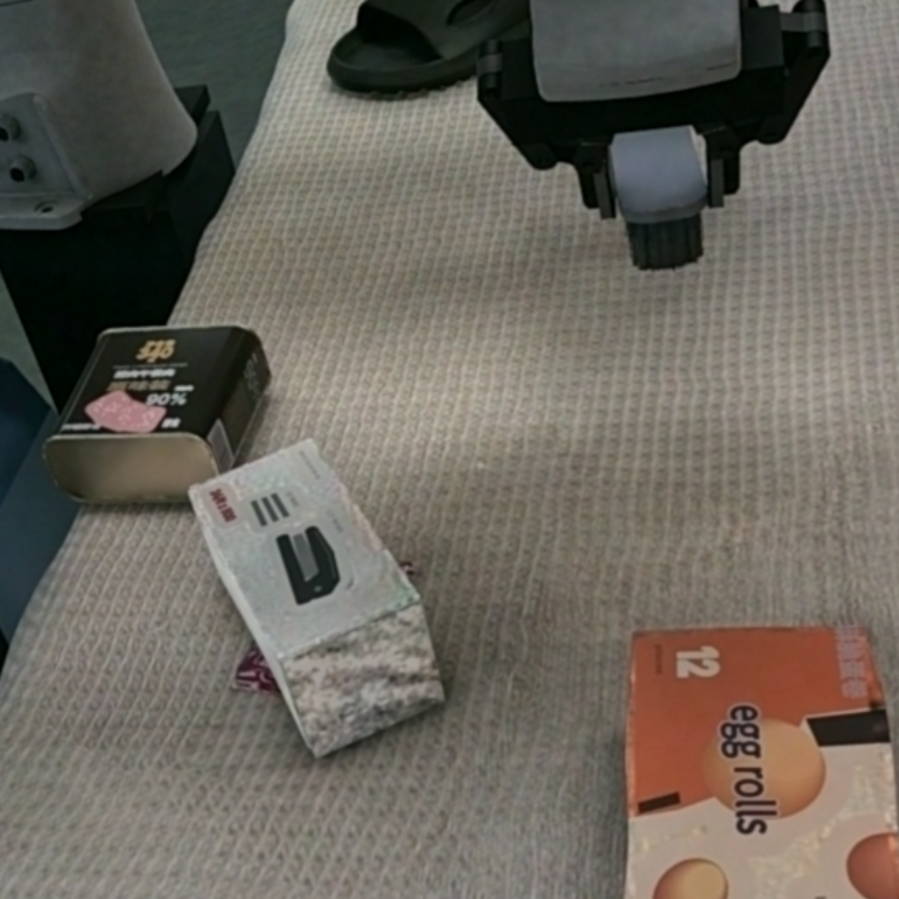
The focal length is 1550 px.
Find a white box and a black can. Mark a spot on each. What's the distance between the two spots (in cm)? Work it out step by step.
White box: at (297, 575), depth ≈ 64.2 cm
Black can: at (196, 405), depth ≈ 77.6 cm
Difference across the image ≈ 9.5 cm
Depth difference = 77.6 - 64.2 = 13.4 cm
Straight-line distance = √(difference across the image² + depth difference²) = √(9.5² + 13.4²) = 16.4 cm
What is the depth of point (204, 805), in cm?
63.8
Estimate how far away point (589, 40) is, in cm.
48.7
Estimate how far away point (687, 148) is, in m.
0.711
